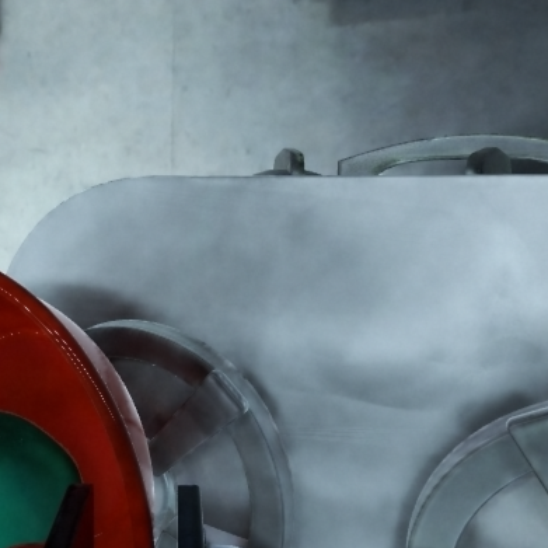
### Does pixel (498, 531) fall at a range of less than 89 millimeters from the camera?
Nope.

### does the camera sit more than 500 millimeters from pixel (407, 419)
Nope.

### Along the viewing direction, how far away is pixel (505, 293)?
181 millimeters or so.

### Compute the depth of pixel (220, 181) in camera coordinates.
The camera is 204 millimeters from pixel (220, 181).

### Estimate the distance from the camera to pixel (16, 274).
Depth: 240 millimeters.

